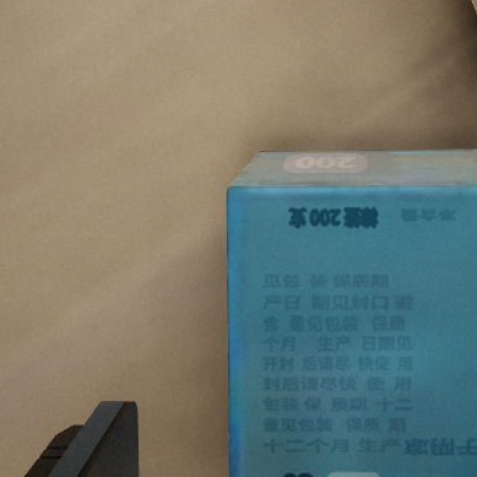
Operator: For this frame, decide whether the end effector is aligned with point x=189, y=426 to within 2.9 cm. Answer yes or no.
Robot: no
Operator: I need to center on point x=6, y=156. Shift left or right?
Robot: Easy: left.
Operator: By how much should the gripper move forward to bring its tips level with point x=6, y=156?
Robot: Looks like 10.1 cm.
Operator: Up-down offset from the TCP line to point x=6, y=156, per the wrist camera?
Robot: Jog 4.8 cm up.
